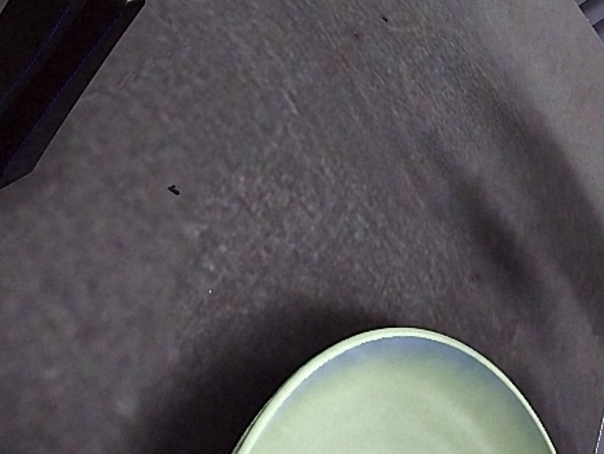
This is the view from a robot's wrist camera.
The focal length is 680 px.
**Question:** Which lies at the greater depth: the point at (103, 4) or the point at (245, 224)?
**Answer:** the point at (245, 224)

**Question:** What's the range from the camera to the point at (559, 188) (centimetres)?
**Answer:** 42.4 centimetres

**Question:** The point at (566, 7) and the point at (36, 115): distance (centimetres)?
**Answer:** 60.7 centimetres

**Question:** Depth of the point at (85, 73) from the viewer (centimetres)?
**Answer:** 14.6 centimetres

